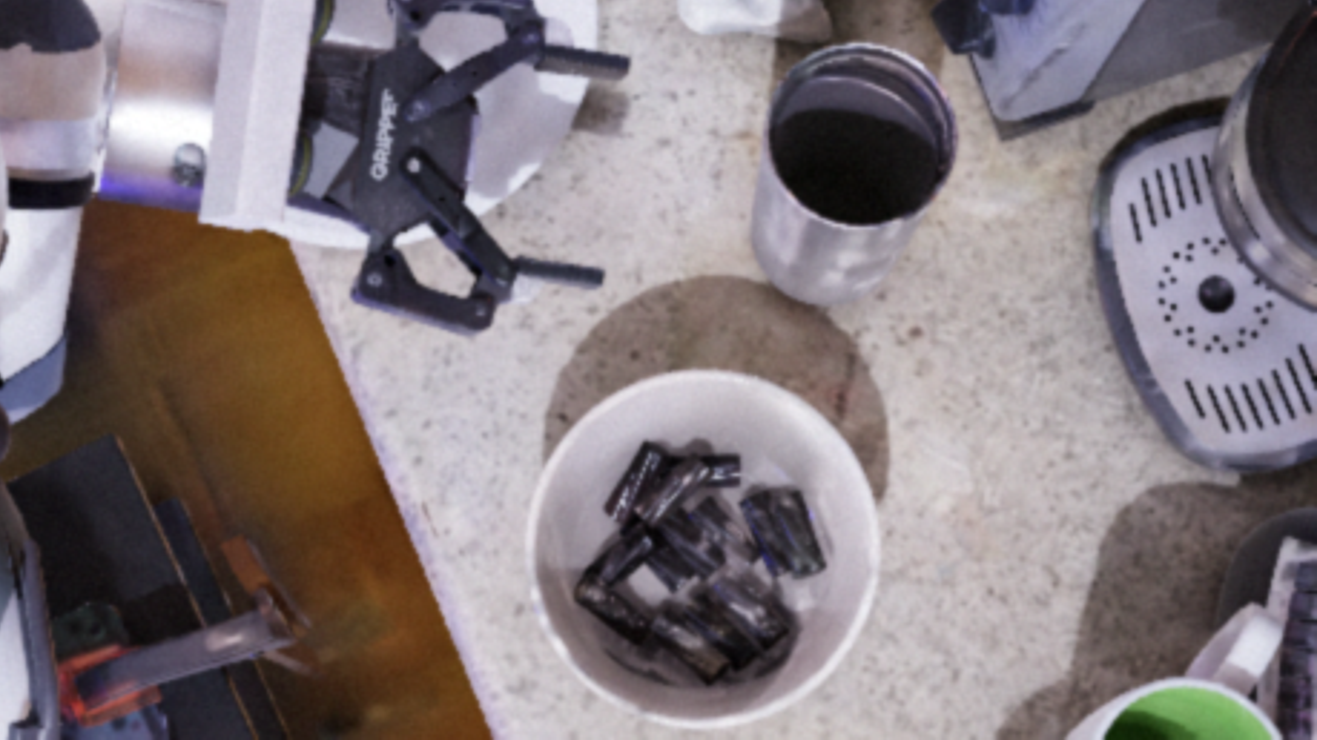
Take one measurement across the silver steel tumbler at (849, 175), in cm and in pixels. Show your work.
Physical span: about 7.5 cm
Edge pixels: (763, 132), (926, 214)
Apparent span = sqrt((926 - 763)^2 + (214 - 132)^2) = 182 px
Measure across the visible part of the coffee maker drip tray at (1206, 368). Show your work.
Physical span: about 15.2 cm
Edge pixels: (1136, 156), (1288, 447)
Apparent span = sqrt((1288 - 1136)^2 + (447 - 156)^2) = 328 px
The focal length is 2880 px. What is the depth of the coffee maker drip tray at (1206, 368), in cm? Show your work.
Distance = focal length * physical span / apparent span = 2880 * 15.2 / 328 = 133.5 cm
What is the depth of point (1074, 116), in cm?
135.8
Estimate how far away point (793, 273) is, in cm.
130.9
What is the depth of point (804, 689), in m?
1.248
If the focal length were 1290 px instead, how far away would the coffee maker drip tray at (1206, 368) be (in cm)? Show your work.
Distance = focal length * physical span / apparent span = 1290 * 15.2 / 328 = 59.8 cm
